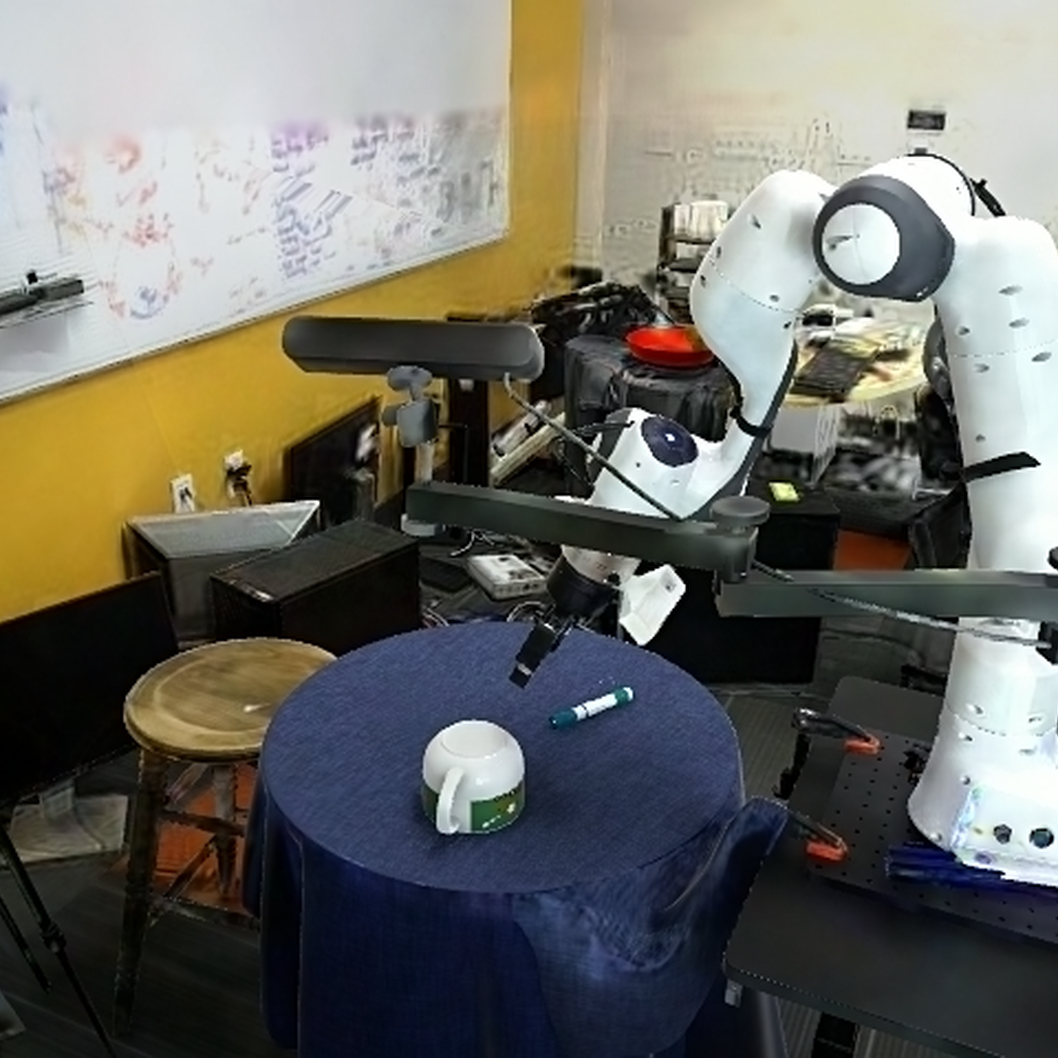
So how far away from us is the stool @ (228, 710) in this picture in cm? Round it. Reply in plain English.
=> Around 181 cm.
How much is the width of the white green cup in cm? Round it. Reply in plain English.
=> Best guess: 11 cm.
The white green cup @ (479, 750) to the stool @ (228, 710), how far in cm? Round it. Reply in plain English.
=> The distance is about 63 cm.
